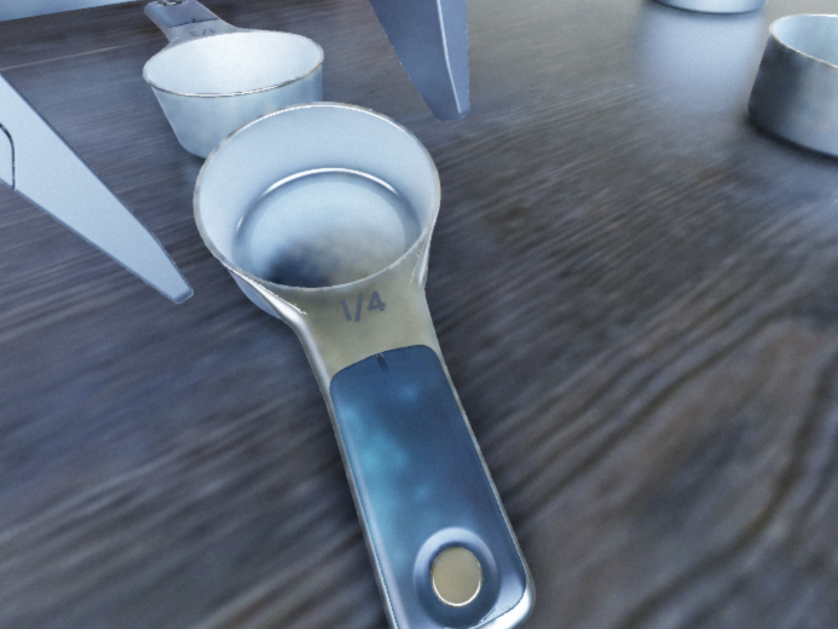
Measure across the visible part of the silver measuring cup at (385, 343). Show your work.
Real size ≈ 13.2 cm
Opposite edges: (274, 108), (519, 626)
Apparent size = √((519 - 274)² + (626 - 108)²) = 573 px
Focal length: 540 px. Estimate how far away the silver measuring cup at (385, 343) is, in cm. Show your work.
Distance = focal length × real size / apparent size = 540 × 13.2 / 573 = 12.4 cm
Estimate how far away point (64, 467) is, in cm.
11.1
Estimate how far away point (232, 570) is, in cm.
9.7
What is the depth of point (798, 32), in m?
0.235
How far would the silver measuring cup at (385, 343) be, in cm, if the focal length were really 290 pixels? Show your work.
Distance = focal length × real size / apparent size = 290 × 13.2 / 573 = 6.7 cm
